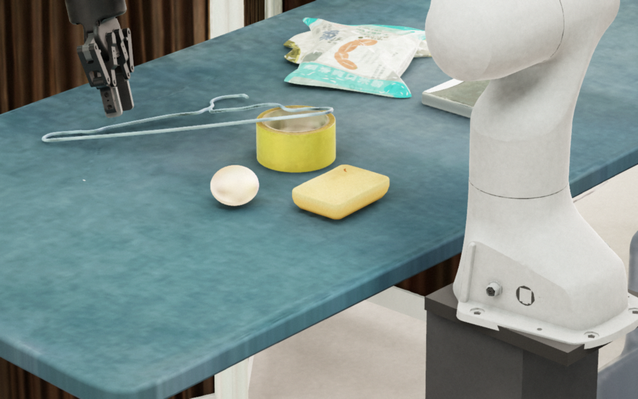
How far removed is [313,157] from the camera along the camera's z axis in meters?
3.06

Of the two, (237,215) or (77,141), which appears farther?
(77,141)

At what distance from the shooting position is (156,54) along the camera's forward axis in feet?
12.00

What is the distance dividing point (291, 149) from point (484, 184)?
1.565 feet

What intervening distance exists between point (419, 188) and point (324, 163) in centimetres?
13.6

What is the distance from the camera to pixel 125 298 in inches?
107.53

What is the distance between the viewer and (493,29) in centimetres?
248.4

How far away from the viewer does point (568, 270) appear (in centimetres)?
260.3

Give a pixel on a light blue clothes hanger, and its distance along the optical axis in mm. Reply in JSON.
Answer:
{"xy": [152, 131], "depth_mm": 3099}

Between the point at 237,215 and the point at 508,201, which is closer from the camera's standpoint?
the point at 508,201

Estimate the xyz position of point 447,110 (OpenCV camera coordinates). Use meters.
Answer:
(0.174, -0.119, 3.246)

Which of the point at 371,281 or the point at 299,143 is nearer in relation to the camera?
the point at 371,281

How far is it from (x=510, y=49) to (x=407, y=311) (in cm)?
179.2

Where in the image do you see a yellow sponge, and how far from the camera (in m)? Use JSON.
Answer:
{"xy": [323, 195], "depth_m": 2.924}

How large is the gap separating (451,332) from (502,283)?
0.10 meters

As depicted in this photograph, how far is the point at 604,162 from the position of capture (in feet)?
10.14

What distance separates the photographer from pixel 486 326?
2.64m

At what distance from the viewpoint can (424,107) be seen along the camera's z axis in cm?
326.5

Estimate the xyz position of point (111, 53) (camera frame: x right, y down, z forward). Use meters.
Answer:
(-0.265, -0.186, 3.065)
